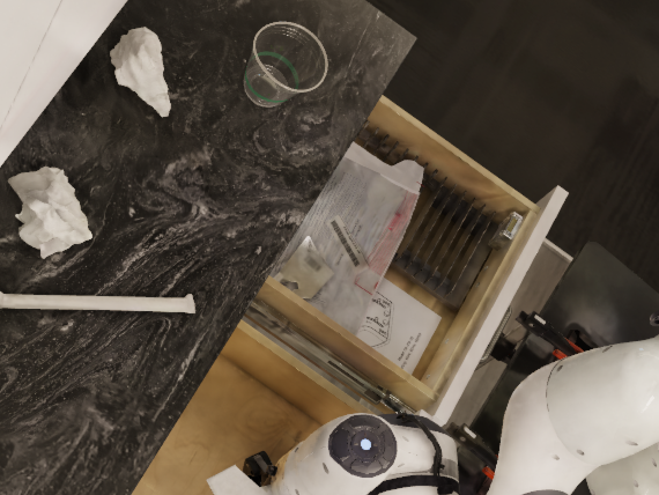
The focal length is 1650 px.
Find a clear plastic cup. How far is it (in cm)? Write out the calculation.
Pixel: (268, 81)
Edge pixels: (244, 77), (321, 43)
Span in the image = sqrt((321 - 244)**2 + (77 - 43)**2) = 84 px
Real span ~ 10.4 cm
Distance from the camera = focal length * real span / span in the image = 1650 * 10.4 / 84 = 204.3 cm
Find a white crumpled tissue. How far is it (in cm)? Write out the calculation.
Pixel: (134, 67)
Edge pixels: (116, 77), (163, 70)
Span in the image = sqrt((163 - 116)**2 + (77 - 70)**2) = 48 px
Real span ~ 5.8 cm
Distance from the camera = focal length * real span / span in the image = 1650 * 5.8 / 48 = 199.4 cm
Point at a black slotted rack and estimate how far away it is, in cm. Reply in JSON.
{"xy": [405, 263], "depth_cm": 222.5}
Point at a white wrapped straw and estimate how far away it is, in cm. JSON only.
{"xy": [36, 303], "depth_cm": 185.7}
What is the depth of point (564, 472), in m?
1.60
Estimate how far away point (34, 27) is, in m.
1.01
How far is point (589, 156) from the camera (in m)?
3.34
